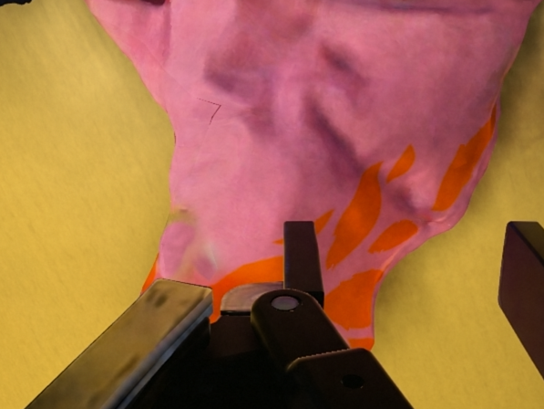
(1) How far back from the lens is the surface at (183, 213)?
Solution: Approximately 218 millimetres
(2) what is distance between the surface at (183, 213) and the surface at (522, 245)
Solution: Approximately 102 millimetres
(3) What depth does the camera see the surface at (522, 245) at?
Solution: Approximately 155 millimetres
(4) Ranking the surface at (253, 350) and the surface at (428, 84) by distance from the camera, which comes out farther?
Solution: The surface at (428, 84)
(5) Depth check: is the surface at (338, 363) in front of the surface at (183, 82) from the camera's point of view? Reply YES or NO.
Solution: YES
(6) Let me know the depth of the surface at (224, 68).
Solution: Approximately 209 millimetres
